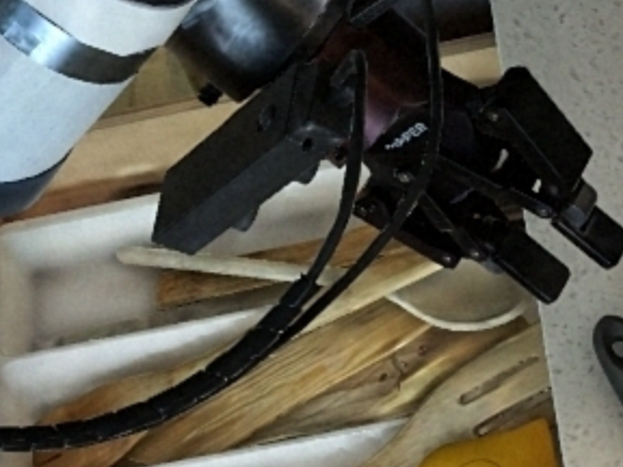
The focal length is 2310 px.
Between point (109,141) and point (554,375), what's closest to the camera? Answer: Point (554,375).
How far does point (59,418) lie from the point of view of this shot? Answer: 140.5 centimeters.
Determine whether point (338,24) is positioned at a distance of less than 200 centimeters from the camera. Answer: Yes.
